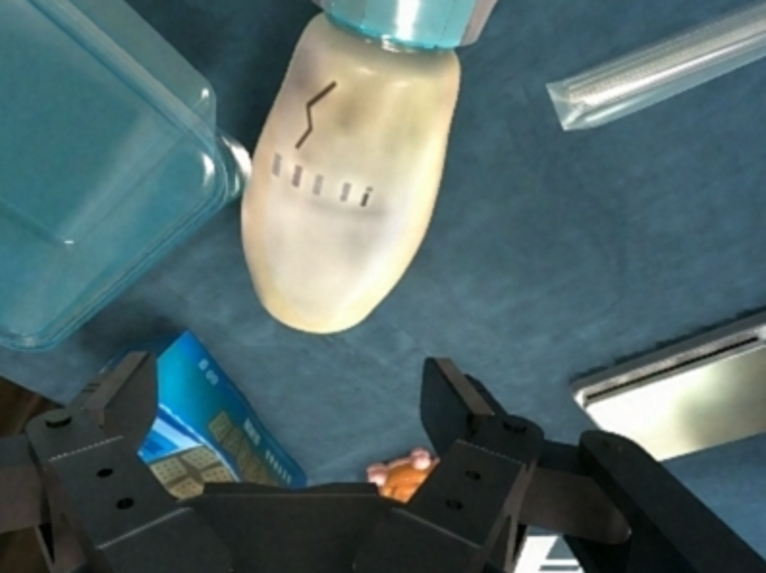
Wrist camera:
Please estimate how far the cream bottle at <301, 215> lies ahead of the gripper tips along its pointing axis. Measure in mm. 23
Please estimate how far the kitchen scale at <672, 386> lies ahead of the gripper tips along its pointing axis. Measure in mm. 100
Please estimate how far point <298, 54> lies ahead of the gripper tips along its pointing axis. Measure in mm. 12
Is the cream bottle at <301, 215> left or right of the gripper, and by how much? Measure in mm. Count left as positive. -4
which direction should the robot hand go, and how much, to face the kitchen scale straight on
Measure in mm. Count left and up as positive. -213, -57
Gripper-frame vertical error to the cream bottle at <301, 215>? Measure in mm. Positive means up. 49
Give the up/down error between the gripper's forward axis and point <298, 54>, measured in the wrist camera view. Measure in mm. Count up as positive. 98
